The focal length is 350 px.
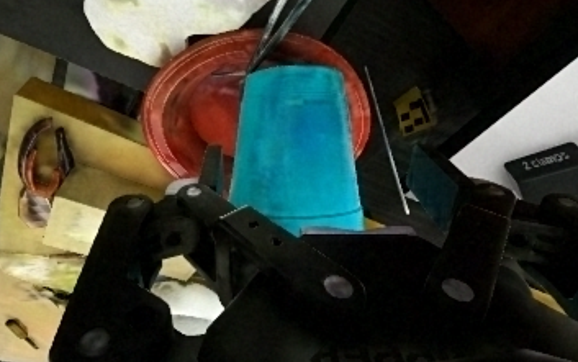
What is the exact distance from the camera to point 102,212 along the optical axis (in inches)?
11.68

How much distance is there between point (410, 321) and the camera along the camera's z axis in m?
0.08

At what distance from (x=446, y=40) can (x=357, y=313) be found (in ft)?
3.90

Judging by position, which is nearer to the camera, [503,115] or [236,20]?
[236,20]

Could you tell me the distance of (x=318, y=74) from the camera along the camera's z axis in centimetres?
19.1

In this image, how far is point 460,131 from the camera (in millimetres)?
505

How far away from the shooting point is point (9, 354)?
670mm

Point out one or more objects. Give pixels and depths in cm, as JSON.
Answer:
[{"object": "small yellow block", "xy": [418, 118], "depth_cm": 125.0}]

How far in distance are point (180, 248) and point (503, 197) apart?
106mm

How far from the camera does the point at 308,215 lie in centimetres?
18.2

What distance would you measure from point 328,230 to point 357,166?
1.37 m

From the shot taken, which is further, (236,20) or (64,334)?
(236,20)

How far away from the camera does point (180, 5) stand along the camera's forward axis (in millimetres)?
196

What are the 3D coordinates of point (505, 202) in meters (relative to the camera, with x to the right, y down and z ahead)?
(0.066, 0.006, 0.119)

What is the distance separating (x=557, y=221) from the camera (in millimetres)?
120

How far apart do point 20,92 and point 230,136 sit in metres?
0.18

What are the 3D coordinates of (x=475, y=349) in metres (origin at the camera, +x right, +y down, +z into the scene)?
(0.035, 0.032, 0.076)

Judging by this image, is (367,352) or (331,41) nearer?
(367,352)
